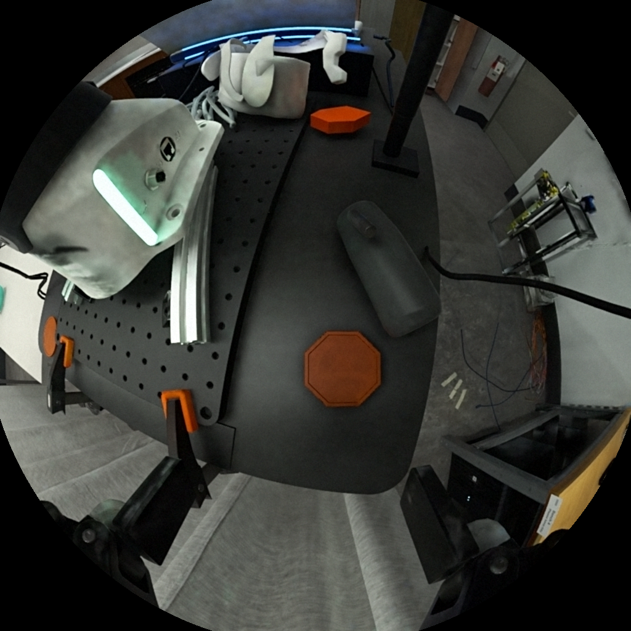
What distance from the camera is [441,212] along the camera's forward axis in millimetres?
1183

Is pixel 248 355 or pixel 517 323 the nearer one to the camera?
pixel 248 355

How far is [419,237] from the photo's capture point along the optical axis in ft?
0.699

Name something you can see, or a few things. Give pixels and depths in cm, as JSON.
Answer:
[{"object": "white vr headset", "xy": [252, 86], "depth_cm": 15.7}, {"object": "coiled grey cable", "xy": [195, 111], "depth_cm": 20.6}, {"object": "dark grey rounded block", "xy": [364, 238], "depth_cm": 16.3}]

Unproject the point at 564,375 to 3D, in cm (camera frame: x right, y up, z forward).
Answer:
(161.8, -39.1, 81.0)

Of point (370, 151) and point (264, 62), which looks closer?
point (264, 62)

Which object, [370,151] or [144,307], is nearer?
[144,307]

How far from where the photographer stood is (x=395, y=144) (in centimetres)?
20.0

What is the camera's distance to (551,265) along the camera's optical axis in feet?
3.049

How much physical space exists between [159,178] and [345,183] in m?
0.188

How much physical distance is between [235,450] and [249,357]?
90 millimetres

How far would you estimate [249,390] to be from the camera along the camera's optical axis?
7.30 inches

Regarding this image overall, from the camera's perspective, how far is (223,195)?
204 mm

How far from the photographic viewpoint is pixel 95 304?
7.20 inches

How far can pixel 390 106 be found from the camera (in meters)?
0.257

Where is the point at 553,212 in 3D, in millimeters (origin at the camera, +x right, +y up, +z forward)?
(1585, 689, 812)

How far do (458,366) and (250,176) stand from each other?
1.220 m

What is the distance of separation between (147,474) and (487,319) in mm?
1687
